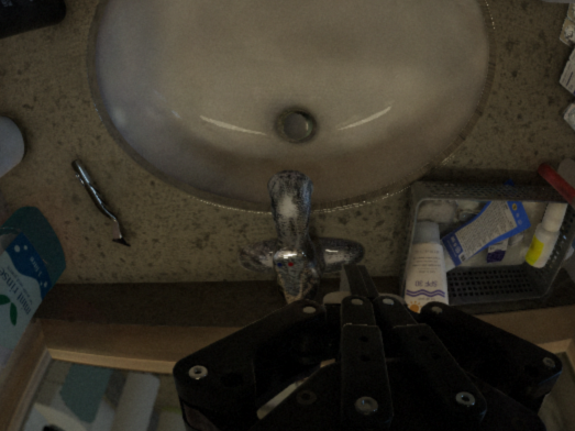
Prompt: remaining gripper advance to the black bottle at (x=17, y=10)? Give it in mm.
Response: 66

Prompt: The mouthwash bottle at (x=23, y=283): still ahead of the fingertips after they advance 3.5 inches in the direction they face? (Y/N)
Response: Y

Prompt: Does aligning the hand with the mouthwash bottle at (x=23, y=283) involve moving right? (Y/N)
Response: N

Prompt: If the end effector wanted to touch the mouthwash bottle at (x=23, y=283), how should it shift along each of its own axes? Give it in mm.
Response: 384 left, 85 down, 144 forward

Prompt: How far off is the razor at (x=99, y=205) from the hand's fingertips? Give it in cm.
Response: 34.2

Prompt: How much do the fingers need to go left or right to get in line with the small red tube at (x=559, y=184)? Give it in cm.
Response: 26.4 right

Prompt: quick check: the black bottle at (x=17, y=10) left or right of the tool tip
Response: left

